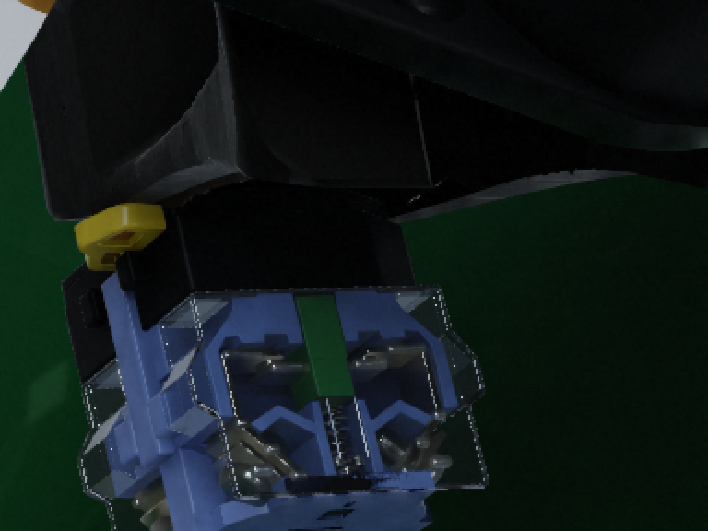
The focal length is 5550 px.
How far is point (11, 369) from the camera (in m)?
0.701
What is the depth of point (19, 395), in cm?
69.8
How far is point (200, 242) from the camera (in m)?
0.577
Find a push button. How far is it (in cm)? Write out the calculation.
Pixel: (318, 382)
Edges: (83, 396), (477, 359)
Size in the image = √((477 − 83)² + (396 − 359)²) = 396 px
Physical size ≈ 4.2 cm
Distance = focal length × physical size / size in the image = 5550 × 4.2 / 396 = 58.9 cm
